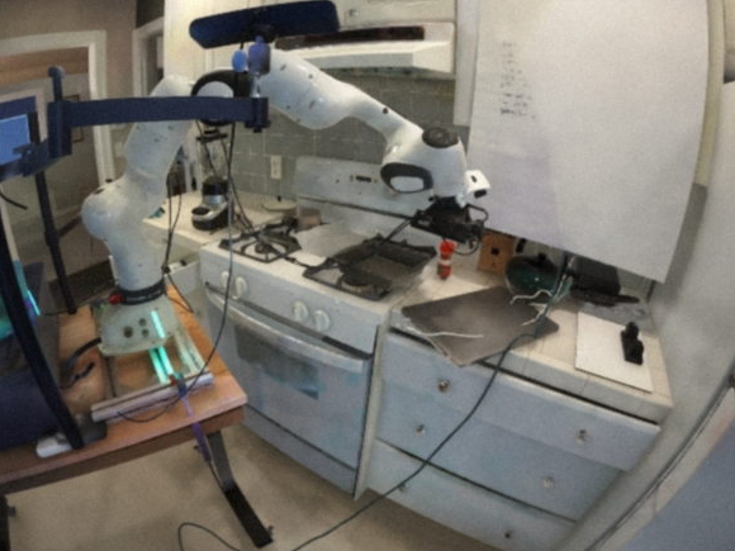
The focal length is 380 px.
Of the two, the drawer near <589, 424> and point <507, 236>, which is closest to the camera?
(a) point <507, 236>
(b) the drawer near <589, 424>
b
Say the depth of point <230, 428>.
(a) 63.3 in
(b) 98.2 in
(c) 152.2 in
a
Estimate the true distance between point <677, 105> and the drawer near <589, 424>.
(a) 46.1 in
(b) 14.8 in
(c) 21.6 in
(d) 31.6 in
d
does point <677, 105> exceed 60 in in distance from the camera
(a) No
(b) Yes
a
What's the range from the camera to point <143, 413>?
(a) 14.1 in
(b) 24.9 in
b
